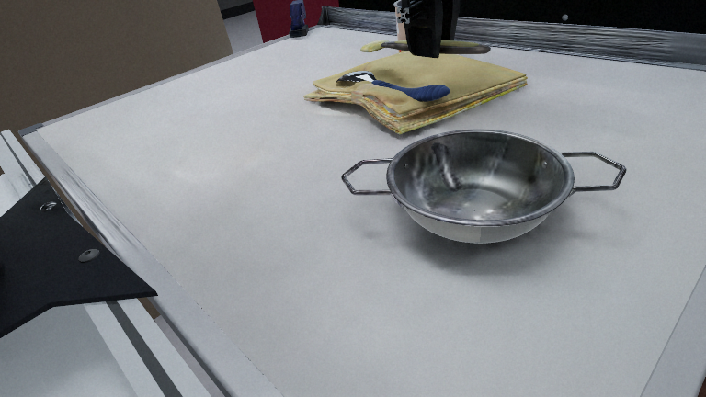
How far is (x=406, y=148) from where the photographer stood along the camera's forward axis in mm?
266

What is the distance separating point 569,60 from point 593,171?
21.2 centimetres

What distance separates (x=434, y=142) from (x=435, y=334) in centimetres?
13.0

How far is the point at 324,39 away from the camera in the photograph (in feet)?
2.06

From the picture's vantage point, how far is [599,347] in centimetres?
17.2

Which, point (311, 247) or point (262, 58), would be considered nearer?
point (311, 247)

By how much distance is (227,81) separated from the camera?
1.722ft

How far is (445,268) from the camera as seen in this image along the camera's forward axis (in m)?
0.22

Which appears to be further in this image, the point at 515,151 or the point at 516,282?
the point at 515,151

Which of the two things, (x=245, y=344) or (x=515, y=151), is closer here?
(x=245, y=344)

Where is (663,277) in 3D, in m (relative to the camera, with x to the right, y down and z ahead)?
(0.143, 0.037, 0.196)

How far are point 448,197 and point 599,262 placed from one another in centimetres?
9.1

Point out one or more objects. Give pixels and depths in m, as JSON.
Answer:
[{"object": "blue-handled spoon", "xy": [432, 92], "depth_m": 0.342}, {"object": "slender utensil", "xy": [454, 48], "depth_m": 0.354}, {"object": "silver metal bowl", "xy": [474, 192], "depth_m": 0.267}]

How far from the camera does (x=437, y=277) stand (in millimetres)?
215

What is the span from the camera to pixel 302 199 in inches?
11.36

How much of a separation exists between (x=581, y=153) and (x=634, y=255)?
61 mm

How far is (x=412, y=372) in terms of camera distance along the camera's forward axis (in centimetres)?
17.4

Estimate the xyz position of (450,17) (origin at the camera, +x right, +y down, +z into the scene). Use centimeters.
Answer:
(8.2, -15.3, 35.8)
